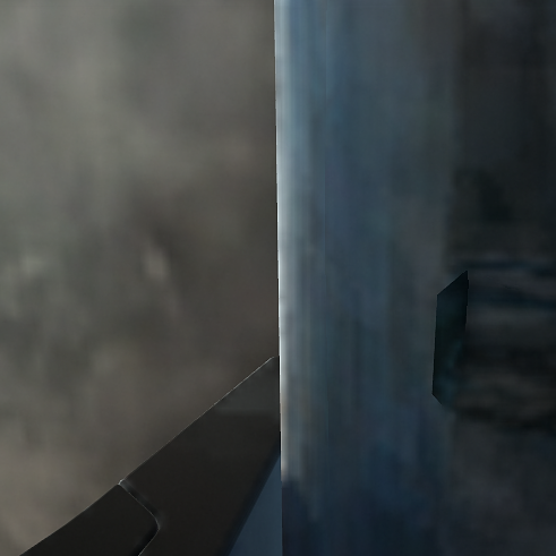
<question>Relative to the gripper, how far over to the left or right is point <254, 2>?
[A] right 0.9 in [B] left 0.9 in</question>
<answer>[B] left 0.9 in</answer>
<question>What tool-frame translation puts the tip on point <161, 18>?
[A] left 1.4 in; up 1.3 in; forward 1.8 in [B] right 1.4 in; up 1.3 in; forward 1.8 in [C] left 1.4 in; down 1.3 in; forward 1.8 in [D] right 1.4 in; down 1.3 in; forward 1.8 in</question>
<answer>[A] left 1.4 in; up 1.3 in; forward 1.8 in</answer>
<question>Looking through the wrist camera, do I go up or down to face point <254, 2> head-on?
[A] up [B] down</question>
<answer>[A] up</answer>
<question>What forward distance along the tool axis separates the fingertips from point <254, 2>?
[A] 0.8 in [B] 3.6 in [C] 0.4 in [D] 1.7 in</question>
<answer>[D] 1.7 in</answer>
